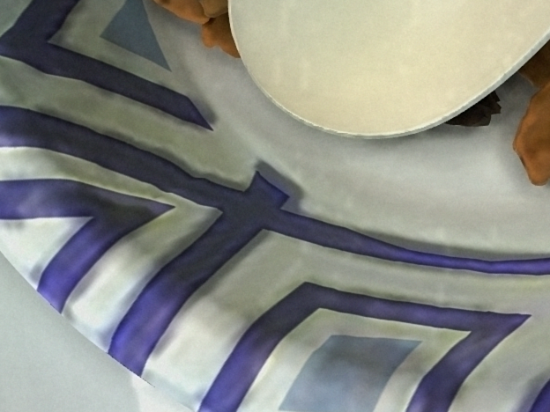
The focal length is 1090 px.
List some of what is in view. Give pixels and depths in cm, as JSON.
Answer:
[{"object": "bran flake", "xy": [548, 151], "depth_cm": 14.2}]

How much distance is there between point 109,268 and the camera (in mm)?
122

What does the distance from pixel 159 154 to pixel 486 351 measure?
47 millimetres

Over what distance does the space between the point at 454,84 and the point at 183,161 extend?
1.41 inches

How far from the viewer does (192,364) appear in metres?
0.120

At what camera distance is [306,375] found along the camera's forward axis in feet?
0.386

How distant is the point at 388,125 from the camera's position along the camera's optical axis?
0.137 metres

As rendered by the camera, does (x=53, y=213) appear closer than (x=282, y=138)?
Yes

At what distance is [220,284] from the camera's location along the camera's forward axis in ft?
0.410

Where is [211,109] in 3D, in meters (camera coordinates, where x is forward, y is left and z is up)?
(0.152, 0.009, 0.013)

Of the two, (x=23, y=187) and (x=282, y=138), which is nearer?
(x=23, y=187)

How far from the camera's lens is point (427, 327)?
0.414ft

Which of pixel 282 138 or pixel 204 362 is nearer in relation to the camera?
pixel 204 362

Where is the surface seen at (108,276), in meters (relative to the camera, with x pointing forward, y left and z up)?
(0.122, 0.018, -0.008)

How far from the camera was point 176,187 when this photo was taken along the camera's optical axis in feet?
0.446

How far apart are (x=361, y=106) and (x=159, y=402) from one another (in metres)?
0.054

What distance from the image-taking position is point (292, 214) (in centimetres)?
14.3
